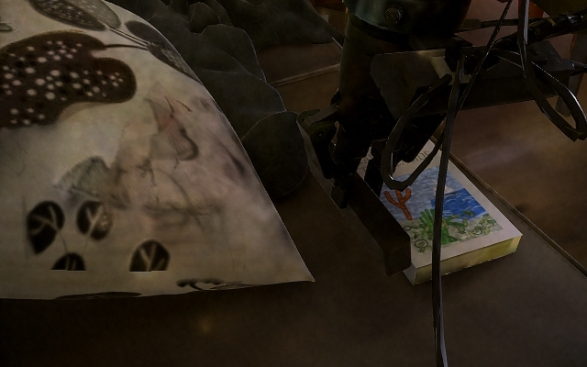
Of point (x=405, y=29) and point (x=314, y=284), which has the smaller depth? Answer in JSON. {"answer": "point (x=405, y=29)"}
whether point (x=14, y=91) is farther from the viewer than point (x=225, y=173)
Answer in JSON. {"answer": false}
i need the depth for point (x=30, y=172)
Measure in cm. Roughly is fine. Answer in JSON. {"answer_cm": 39}
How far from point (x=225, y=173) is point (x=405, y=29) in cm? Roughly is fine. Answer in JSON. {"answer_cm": 22}
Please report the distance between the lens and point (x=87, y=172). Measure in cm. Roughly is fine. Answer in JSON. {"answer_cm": 41}
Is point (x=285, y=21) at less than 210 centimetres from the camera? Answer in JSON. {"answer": true}
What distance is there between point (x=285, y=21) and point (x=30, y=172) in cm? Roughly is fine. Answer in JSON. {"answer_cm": 64}
